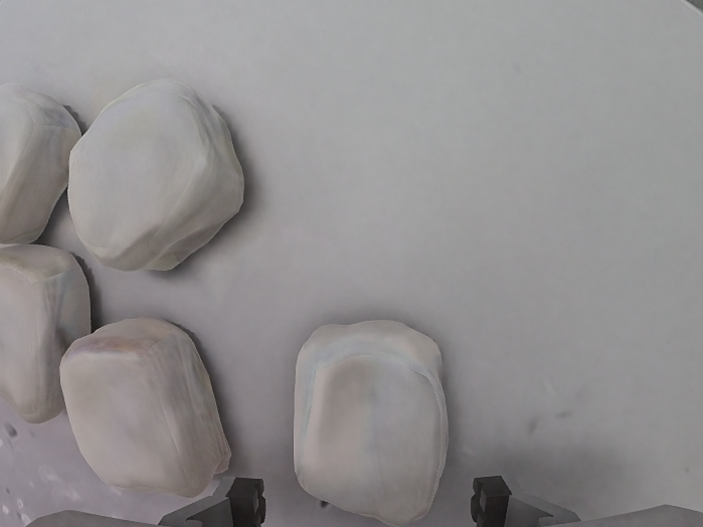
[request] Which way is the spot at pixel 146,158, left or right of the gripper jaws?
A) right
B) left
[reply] B
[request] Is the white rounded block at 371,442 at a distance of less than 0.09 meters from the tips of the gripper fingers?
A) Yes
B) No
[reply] A
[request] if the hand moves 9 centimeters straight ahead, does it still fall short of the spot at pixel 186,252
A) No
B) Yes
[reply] A
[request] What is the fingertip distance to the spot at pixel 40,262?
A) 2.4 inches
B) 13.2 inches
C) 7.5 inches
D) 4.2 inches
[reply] C
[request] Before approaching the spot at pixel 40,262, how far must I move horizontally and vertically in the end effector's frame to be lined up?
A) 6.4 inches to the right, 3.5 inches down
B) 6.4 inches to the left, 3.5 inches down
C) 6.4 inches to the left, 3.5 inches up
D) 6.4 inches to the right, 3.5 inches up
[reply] C
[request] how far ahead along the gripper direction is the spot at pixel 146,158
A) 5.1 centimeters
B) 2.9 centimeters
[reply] B
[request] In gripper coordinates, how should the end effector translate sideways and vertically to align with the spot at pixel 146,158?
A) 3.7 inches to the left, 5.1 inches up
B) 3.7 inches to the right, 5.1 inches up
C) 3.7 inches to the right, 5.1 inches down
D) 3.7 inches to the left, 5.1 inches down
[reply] A
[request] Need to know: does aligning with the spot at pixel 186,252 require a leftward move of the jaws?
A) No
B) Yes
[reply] B
